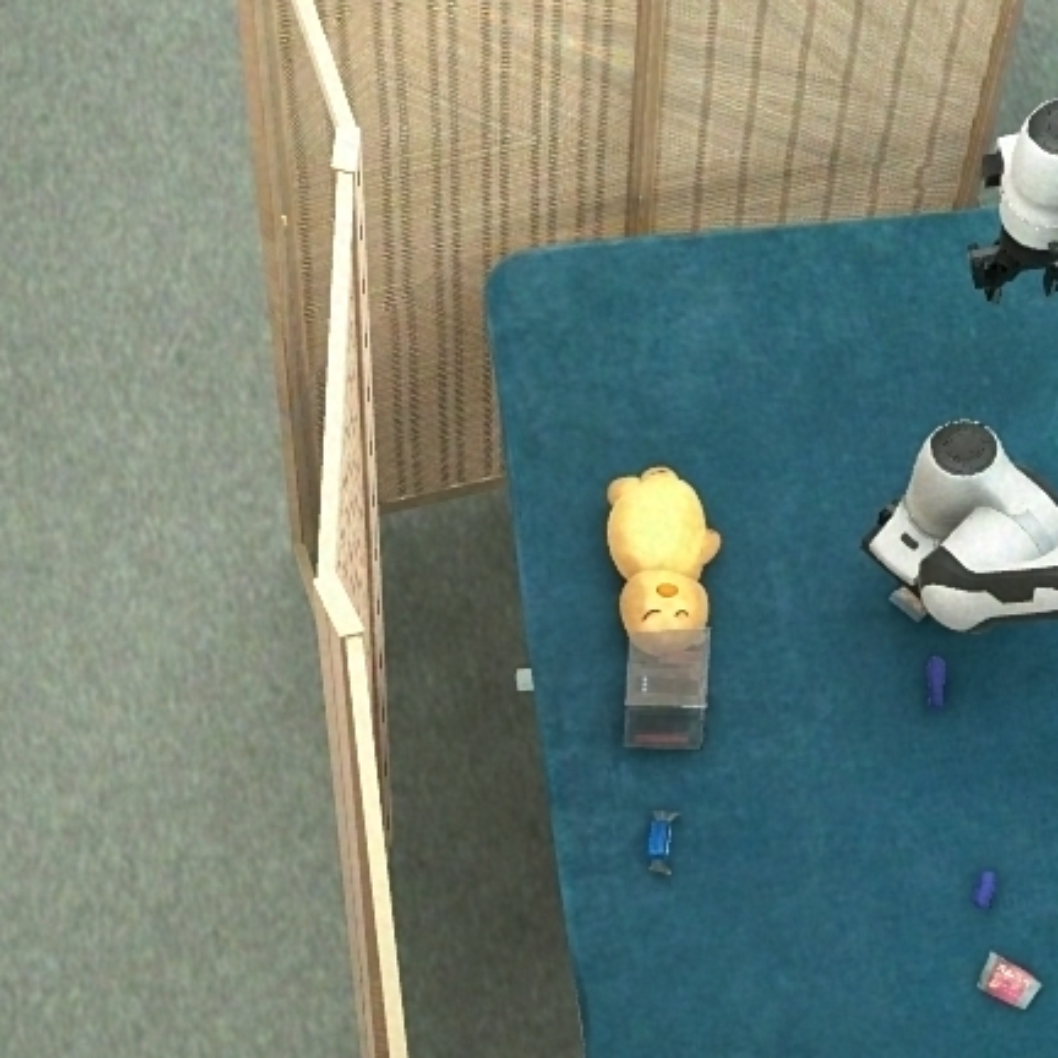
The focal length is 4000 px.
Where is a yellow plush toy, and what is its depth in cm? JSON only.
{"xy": [650, 532], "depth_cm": 435.7}
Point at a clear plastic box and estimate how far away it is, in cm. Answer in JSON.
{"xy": [655, 718], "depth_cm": 428.0}
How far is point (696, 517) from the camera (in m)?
4.39
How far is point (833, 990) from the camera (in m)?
4.25
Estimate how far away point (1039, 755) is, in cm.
439.3
